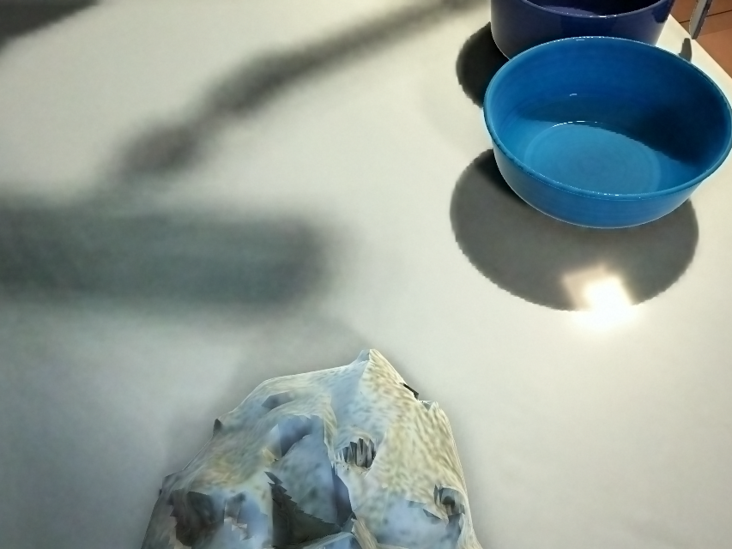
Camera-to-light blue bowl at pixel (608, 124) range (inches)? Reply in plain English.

The camera sees the light blue bowl at pixel (608, 124) at a depth of 17.0 inches.

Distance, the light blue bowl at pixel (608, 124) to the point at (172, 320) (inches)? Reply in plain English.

Going straight from the light blue bowl at pixel (608, 124) to the point at (172, 320) covers 10.0 inches.

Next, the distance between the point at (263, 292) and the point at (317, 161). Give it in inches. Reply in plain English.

The Euclidean distance from the point at (263, 292) to the point at (317, 161) measures 3.6 inches.

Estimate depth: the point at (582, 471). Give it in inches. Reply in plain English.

The estimated depth of the point at (582, 471) from the camera is 12.4 inches.

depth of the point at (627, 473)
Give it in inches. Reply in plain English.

Looking through the camera, the point at (627, 473) is about 12.4 inches away.

